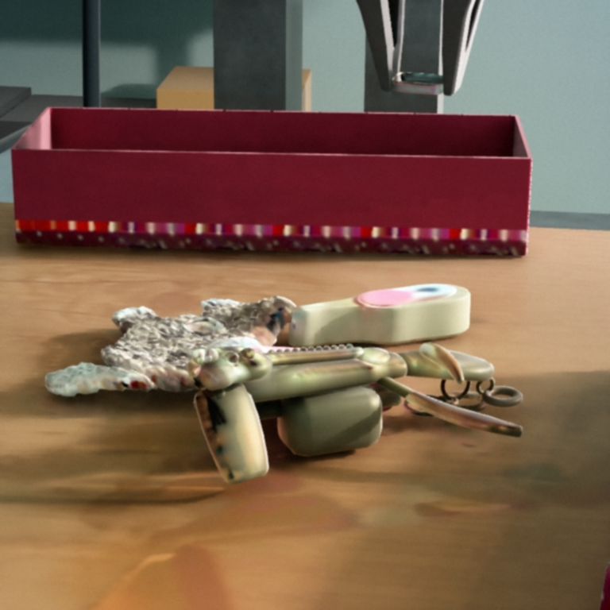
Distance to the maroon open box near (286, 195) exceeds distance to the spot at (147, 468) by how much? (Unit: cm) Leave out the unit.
15.2

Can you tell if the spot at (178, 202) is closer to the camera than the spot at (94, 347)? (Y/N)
N.

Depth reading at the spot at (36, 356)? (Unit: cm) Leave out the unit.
46.4

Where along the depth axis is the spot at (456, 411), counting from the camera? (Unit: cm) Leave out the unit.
39.5

